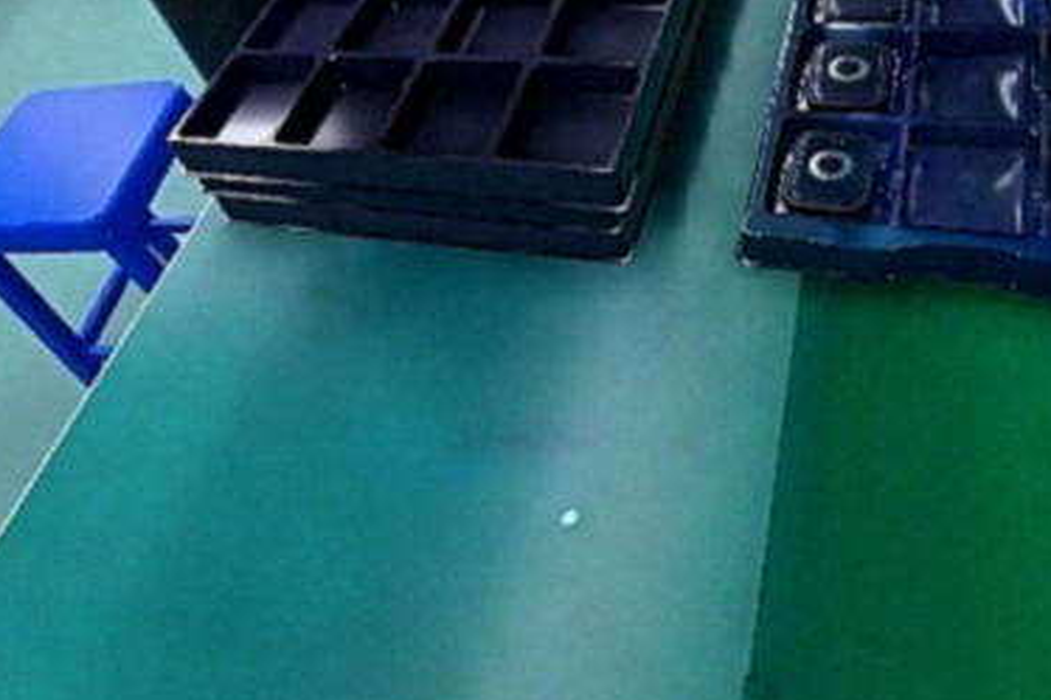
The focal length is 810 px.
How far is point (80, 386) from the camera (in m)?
1.47
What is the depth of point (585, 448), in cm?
35.5
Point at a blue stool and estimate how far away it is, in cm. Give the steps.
Pixel: (66, 158)
Opposite edges: (8, 305), (173, 81)
Span in pixels = √((173 - 8)² + (305 - 81)²) = 278 px
True span ≈ 39.7 cm
Distance = focal length · true span / span in pixels = 810 · 39.7 / 278 = 115.7 cm
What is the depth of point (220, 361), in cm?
42.3
